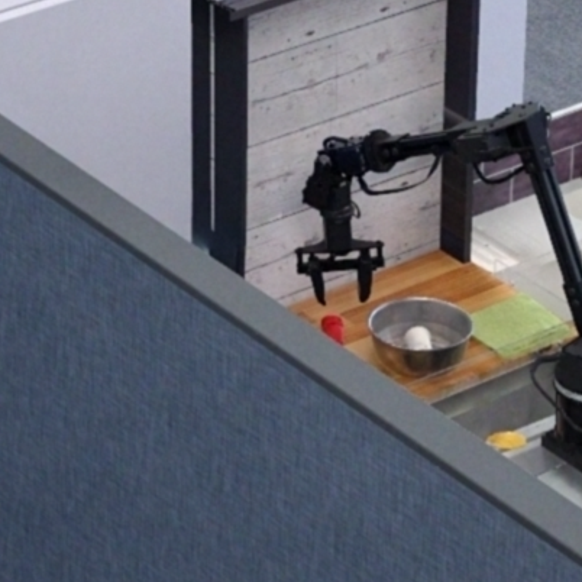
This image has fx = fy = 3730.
the spot at (492, 532) depth (from camera): 3.66 metres
distant one of the spot at (78, 83), the spot at (164, 435): The spot at (78, 83)
the spot at (400, 62) ↔ the spot at (100, 449) distance: 0.56 metres
